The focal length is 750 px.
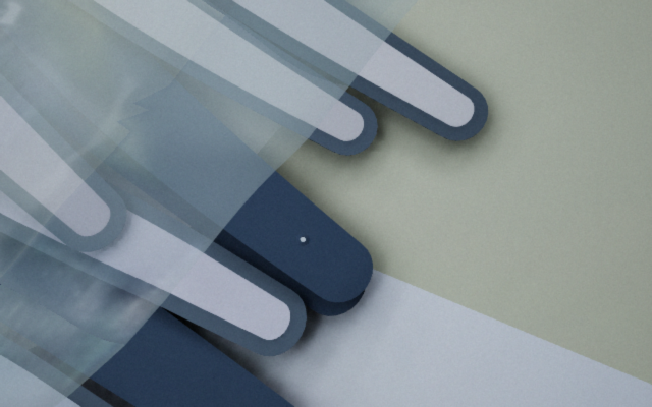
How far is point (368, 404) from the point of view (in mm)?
328

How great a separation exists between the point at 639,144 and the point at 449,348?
141 millimetres

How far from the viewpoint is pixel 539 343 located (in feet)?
1.109

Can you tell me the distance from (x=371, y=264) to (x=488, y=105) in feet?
0.348

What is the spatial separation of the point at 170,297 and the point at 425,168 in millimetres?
135

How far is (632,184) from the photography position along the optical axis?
14.29 inches

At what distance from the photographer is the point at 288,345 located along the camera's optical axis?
0.321 meters

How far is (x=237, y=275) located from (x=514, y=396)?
134 mm

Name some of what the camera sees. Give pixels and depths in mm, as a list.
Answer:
- bagged strap (289, 233): 333 mm

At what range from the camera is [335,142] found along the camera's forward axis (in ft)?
1.162

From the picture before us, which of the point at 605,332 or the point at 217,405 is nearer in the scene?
the point at 217,405

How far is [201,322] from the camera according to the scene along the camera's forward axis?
0.324 m

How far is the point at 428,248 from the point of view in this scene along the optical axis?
0.351 m

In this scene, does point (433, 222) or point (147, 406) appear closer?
point (147, 406)

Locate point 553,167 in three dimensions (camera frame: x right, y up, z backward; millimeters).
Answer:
(111, 18, -365)

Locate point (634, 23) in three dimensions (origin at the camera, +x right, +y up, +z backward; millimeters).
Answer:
(161, 94, -390)

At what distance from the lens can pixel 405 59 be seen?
14.57 inches
